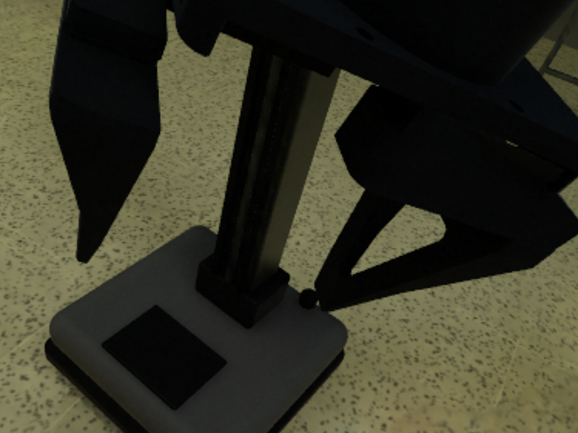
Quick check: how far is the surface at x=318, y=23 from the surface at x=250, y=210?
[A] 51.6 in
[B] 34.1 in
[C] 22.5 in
B
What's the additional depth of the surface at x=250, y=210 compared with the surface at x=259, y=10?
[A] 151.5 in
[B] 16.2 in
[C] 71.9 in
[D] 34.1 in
D
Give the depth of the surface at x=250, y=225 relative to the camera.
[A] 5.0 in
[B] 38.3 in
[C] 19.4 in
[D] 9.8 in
B
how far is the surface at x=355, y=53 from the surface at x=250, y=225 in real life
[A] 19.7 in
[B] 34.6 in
B
